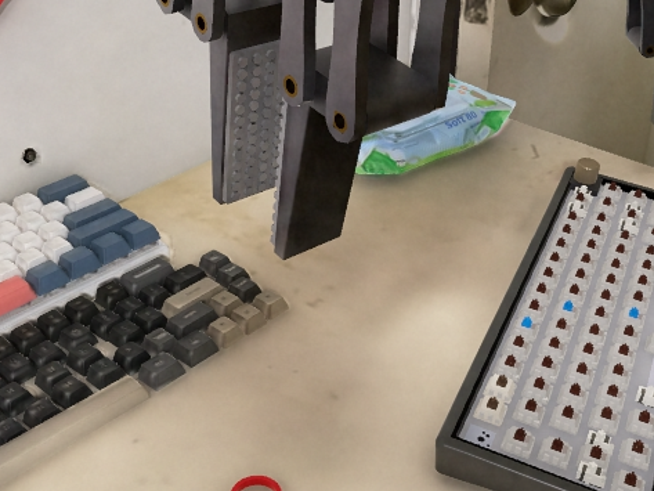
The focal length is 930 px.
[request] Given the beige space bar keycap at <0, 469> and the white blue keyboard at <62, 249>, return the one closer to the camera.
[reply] beige space bar keycap
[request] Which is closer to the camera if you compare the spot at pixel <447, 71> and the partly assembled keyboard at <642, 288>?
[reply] spot at pixel <447, 71>
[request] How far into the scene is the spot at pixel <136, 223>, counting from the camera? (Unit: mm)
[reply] 640
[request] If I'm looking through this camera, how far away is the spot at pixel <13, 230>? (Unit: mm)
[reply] 625
